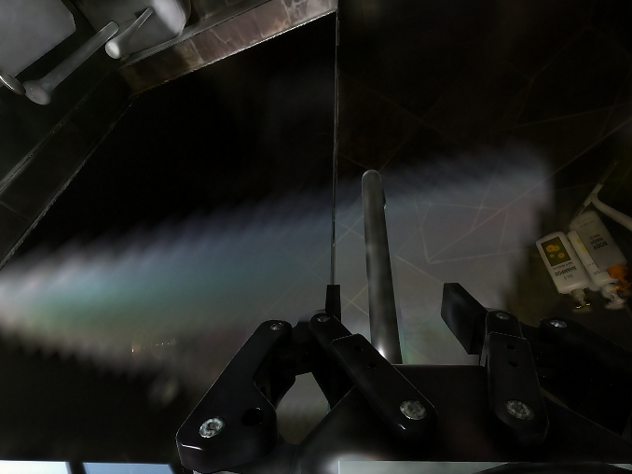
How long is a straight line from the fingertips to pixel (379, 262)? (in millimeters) I estimate 46 mm.
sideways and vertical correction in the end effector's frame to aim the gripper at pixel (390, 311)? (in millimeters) The gripper should go 4 mm right and 18 mm down.
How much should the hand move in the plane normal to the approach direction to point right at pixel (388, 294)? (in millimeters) Aligning the claw with pixel (388, 294) in the gripper frame takes 4 mm right and 10 mm down.
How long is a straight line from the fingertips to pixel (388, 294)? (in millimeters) I estimate 28 mm.
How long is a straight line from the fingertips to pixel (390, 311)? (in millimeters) I estimate 24 mm.
